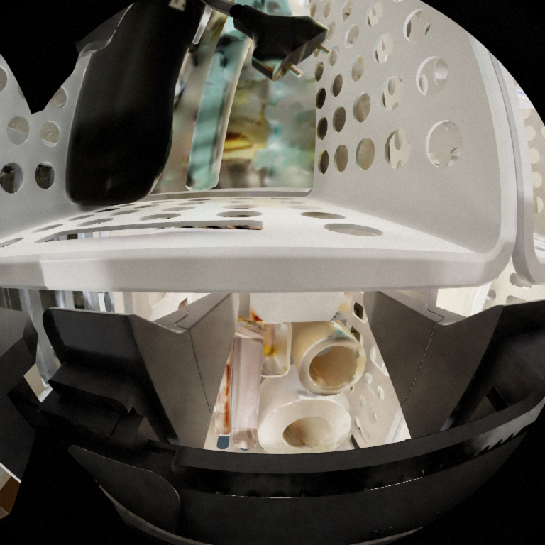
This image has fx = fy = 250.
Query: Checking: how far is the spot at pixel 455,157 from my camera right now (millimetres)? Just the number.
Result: 126
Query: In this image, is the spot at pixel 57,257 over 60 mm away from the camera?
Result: no
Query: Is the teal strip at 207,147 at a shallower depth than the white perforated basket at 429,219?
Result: no
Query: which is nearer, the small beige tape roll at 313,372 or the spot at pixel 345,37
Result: spot at pixel 345,37
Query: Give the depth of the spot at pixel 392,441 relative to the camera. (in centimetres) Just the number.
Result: 10.5
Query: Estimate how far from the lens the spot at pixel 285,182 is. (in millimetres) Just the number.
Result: 137
